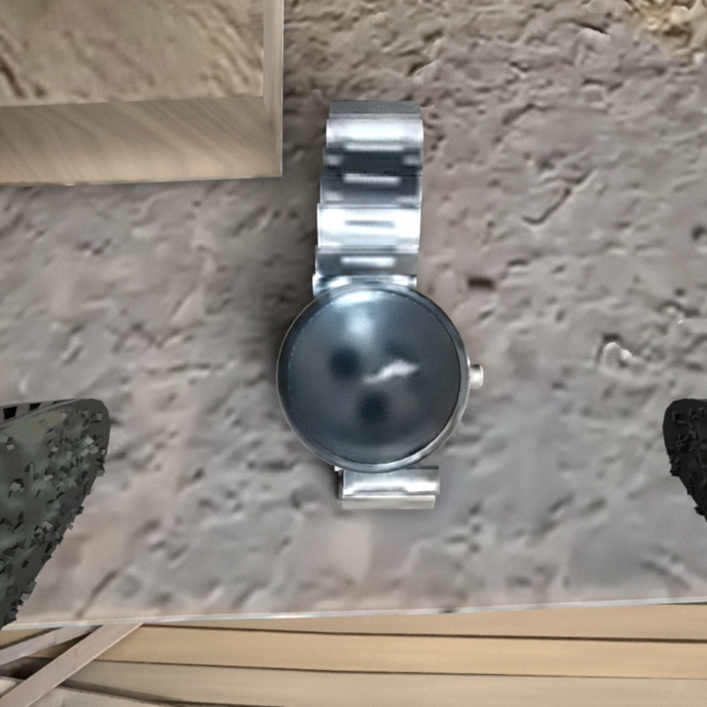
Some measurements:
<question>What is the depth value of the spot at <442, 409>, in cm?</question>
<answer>Estimated at 12 cm.</answer>
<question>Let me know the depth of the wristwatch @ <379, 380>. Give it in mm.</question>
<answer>Approximately 120 mm.</answer>
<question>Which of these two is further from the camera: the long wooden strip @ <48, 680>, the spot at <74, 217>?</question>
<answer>It's the long wooden strip @ <48, 680>.</answer>
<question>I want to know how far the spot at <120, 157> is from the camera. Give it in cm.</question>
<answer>14 cm or so.</answer>
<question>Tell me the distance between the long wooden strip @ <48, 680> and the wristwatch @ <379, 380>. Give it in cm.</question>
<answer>82 cm</answer>
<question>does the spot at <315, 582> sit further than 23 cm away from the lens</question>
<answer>no</answer>
